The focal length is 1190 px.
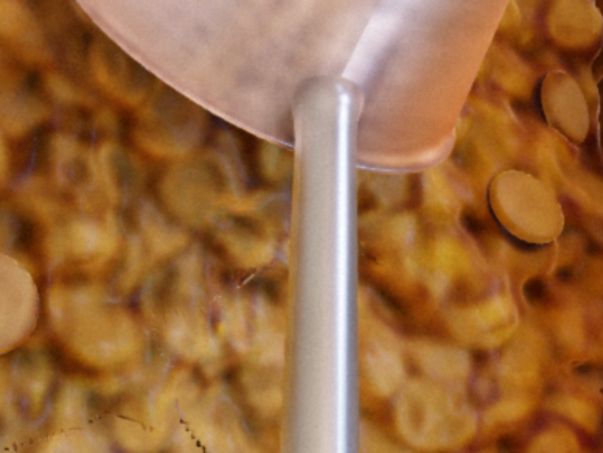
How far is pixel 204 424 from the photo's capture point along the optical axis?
355 millimetres

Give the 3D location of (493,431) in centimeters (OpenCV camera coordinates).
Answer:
(6.0, 6.4, 37.8)

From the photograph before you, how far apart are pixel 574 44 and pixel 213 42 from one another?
0.707 ft

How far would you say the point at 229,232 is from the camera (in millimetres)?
366

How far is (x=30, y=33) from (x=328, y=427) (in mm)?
148

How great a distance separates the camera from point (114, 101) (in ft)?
1.11

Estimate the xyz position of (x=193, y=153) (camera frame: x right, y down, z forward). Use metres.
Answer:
(-0.032, -0.022, 0.351)

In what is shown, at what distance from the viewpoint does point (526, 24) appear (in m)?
0.45

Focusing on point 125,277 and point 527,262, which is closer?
point 125,277

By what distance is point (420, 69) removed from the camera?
28.9 centimetres

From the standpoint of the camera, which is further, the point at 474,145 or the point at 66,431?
the point at 474,145

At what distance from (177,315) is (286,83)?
0.10 metres

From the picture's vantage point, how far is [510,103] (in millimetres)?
430

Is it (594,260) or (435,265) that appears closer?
(435,265)

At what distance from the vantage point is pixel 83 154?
33.5 cm

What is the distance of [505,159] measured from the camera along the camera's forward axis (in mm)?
410

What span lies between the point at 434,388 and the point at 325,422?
0.14m
